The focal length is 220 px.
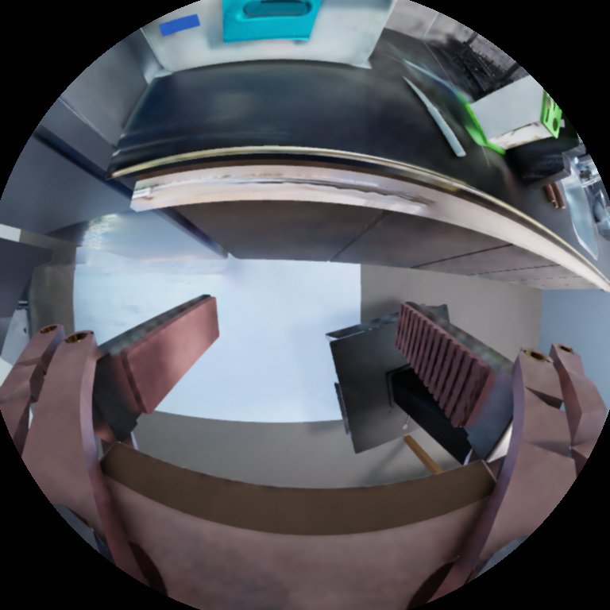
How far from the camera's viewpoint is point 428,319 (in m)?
0.07

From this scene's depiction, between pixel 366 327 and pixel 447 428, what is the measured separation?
603 millimetres

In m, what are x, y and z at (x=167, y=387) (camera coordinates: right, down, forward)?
(-0.041, 0.025, 0.054)

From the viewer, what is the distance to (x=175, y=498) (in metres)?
0.01

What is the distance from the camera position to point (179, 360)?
6.3 centimetres

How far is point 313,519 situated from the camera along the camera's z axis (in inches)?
0.50

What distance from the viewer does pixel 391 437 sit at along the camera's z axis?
856mm

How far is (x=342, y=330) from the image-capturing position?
39.05 inches

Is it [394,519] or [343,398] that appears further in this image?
[343,398]

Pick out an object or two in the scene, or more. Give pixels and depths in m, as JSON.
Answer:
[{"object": "grey handled knife", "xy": [459, 152], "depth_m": 0.219}, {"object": "green white knife block", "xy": [488, 135], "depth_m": 0.220}]

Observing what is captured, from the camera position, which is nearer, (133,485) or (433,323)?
(133,485)

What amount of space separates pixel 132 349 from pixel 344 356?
82.6cm

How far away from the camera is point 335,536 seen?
0.01 m

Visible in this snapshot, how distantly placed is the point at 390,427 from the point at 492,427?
40.79 inches

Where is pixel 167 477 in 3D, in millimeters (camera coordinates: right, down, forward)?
(-14, 17, 14)

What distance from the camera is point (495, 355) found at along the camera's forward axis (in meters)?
0.04

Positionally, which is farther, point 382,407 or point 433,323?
point 382,407
